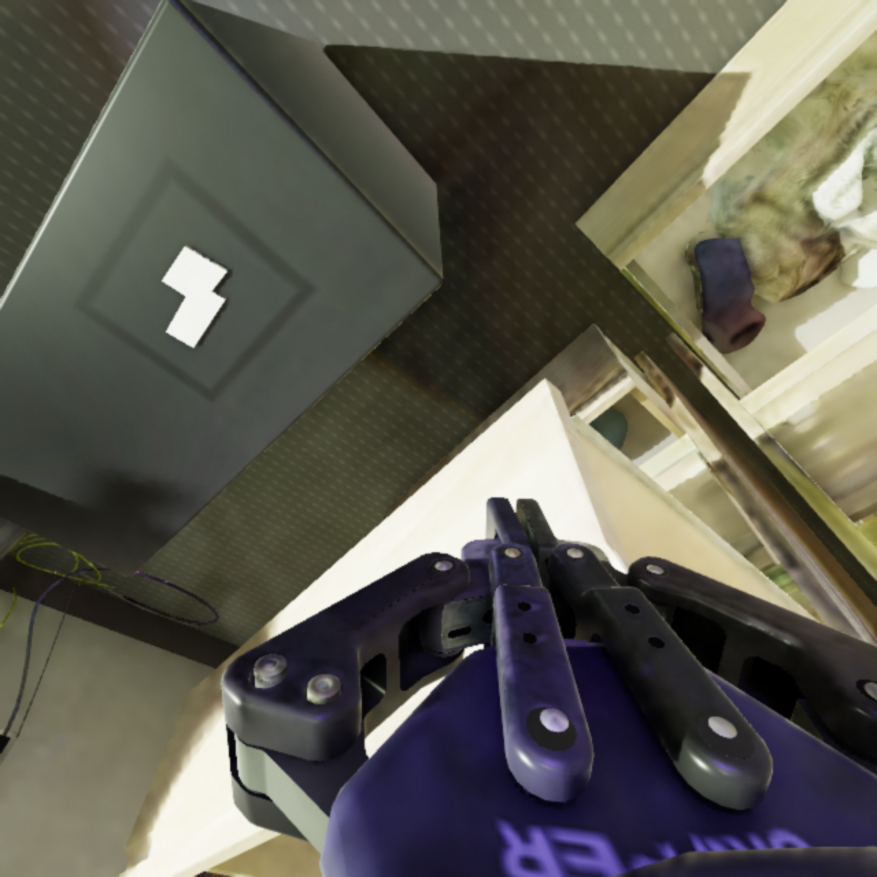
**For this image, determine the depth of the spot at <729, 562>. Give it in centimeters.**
approx. 41.8 cm

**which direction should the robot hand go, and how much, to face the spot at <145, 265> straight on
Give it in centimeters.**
left by 24.5 cm, up by 9.9 cm

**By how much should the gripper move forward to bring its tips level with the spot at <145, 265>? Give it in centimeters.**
approx. 25.3 cm

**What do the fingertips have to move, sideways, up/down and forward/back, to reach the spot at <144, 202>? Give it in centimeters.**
left by 23.1 cm, up by 14.1 cm, forward by 23.7 cm

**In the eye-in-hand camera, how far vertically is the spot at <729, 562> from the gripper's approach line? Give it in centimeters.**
down by 14.5 cm

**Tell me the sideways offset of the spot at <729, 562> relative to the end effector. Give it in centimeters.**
right by 23.3 cm

